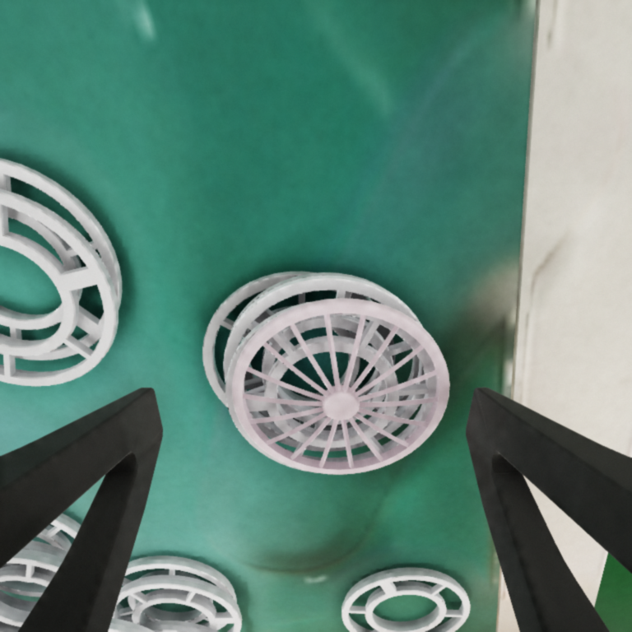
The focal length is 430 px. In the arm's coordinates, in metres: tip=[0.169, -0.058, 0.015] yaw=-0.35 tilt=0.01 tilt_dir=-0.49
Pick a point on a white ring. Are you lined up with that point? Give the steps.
White ring: pixel (223, 321)
Going straight down, the gripper lands at: (314, 354)
Error right in the image ≈ -0.024 m
Error up in the image ≈ 0.013 m
Image right, in the arm's axes = (cos(yaw), sin(yaw)) = (cos(-0.35), sin(-0.35)) = (0.939, -0.343)
Image up, in the arm's axes = (-sin(yaw), cos(yaw)) = (0.343, 0.939)
Move = error right × image right + error up × image up = -0.024 × (0.939, -0.343) + 0.013 × (0.343, 0.939) = (-0.018, 0.020) m
Goal = tip + move = (0.169, -0.058) + (-0.018, 0.020) = (0.151, -0.038) m
Distance to move = √((-0.018)² + 0.020²) = 0.027 m
Lined up (within 0.02 m)? 0.027 ≥ 0.02, so no
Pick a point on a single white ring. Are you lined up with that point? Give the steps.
Single white ring: pixel (421, 587)
Going straight down, the gripper lands at: (314, 354)
Error right in the image ≈ 0.042 m
Error up in the image ≈ -0.109 m
Image right, in the arm's axes = (cos(yaw), sin(yaw)) = (cos(-0.35), sin(-0.35)) = (0.939, -0.343)
Image up, in the arm's axes = (-sin(yaw), cos(yaw)) = (0.343, 0.939)
Move = error right × image right + error up × image up = 0.042 × (0.939, -0.343) + (-0.109) × (0.343, 0.939) = (0.002, -0.117) m
Goal = tip + move = (0.169, -0.058) + (0.002, -0.117) = (0.171, -0.175) m
Distance to move = √(0.002² + (-0.117)²) = 0.117 m
Lined up (within 0.02 m)? 0.117 ≥ 0.02, so no
